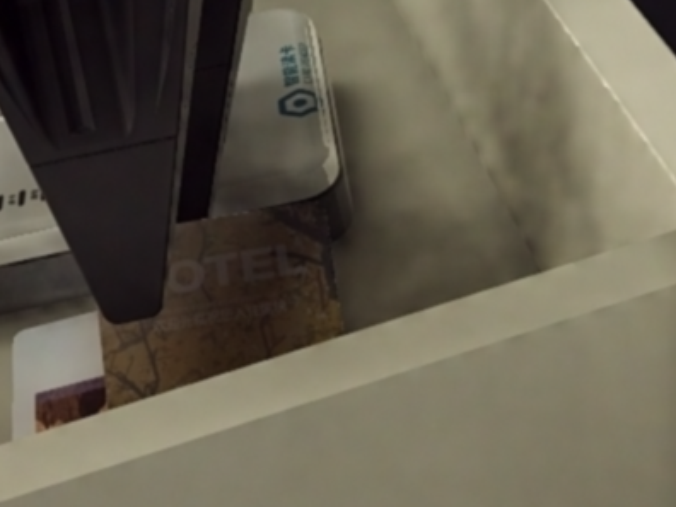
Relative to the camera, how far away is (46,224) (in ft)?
1.235

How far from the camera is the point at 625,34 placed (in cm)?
26.6

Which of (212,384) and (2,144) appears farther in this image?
(2,144)

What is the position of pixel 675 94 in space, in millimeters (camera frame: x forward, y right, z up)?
(249, 59, 28)

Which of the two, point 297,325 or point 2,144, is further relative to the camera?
point 2,144

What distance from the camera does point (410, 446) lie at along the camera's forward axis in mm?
238

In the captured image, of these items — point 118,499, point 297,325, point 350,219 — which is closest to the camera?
point 118,499

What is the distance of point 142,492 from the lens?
229 millimetres

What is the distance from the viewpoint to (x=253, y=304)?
317 millimetres

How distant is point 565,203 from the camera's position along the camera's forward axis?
0.315 m

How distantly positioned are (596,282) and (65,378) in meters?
0.178

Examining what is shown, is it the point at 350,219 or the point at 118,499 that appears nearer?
the point at 118,499

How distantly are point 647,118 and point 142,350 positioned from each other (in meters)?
0.129

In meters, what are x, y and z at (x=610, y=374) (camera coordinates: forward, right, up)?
(0.239, 0.046, -0.020)

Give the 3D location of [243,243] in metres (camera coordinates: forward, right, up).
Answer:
(0.320, -0.021, 0.002)

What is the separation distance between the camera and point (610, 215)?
0.919 feet

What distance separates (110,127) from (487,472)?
9.3cm

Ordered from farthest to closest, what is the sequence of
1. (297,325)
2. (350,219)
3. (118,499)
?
(350,219)
(297,325)
(118,499)

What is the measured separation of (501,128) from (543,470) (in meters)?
0.132

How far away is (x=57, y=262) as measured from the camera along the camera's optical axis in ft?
1.252

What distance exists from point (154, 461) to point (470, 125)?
0.202 meters

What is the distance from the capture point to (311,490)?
0.784ft

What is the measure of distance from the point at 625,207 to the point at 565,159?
38mm
